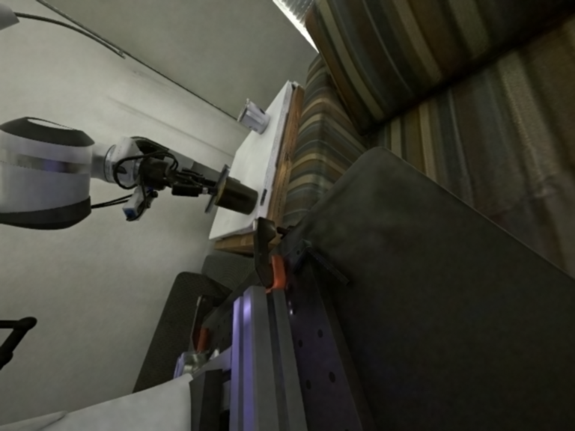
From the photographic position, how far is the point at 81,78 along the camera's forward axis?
926 mm

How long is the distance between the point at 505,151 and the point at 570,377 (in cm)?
40.0

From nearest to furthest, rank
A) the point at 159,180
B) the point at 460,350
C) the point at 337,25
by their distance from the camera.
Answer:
the point at 460,350 < the point at 159,180 < the point at 337,25

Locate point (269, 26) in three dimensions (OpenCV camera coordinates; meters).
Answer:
(-0.085, -0.910, 0.839)

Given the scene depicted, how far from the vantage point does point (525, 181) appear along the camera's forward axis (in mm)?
272

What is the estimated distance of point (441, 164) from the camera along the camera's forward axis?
1.218ft

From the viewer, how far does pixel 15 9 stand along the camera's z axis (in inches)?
32.73

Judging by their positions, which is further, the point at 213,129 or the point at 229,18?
the point at 213,129

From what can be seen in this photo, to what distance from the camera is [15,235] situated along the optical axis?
0.734 m

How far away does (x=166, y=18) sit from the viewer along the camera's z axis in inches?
34.46

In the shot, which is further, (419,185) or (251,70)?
(251,70)

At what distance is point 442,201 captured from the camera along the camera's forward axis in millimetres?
109

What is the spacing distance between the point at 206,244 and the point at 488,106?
129.3 centimetres

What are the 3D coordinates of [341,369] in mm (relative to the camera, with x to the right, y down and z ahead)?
(35, 99, 112)

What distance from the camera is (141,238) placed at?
3.165 feet

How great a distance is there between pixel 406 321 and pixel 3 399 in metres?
1.429

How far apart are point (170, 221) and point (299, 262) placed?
1.138 m

